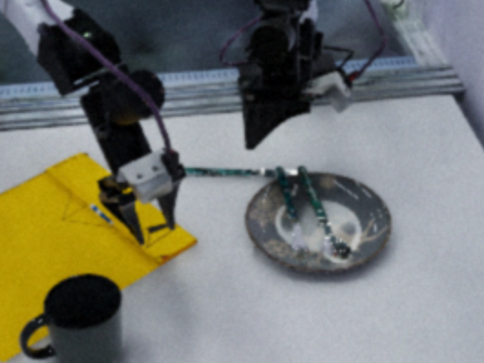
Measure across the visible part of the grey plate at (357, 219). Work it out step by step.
True size ≈ 21.6 cm
Opposite edges: (245, 221), (390, 221)
Size in the image = 390 − 245 = 145 px
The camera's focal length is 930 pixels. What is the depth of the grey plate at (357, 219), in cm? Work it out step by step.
Distance = focal length × true size ÷ size in the image = 930 × 21.6 ÷ 145 = 138.5 cm
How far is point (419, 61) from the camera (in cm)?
180.4
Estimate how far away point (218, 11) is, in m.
1.913
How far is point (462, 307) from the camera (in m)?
1.284
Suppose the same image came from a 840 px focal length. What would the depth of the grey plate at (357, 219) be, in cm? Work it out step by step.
Distance = focal length × true size ÷ size in the image = 840 × 21.6 ÷ 145 = 125.1 cm
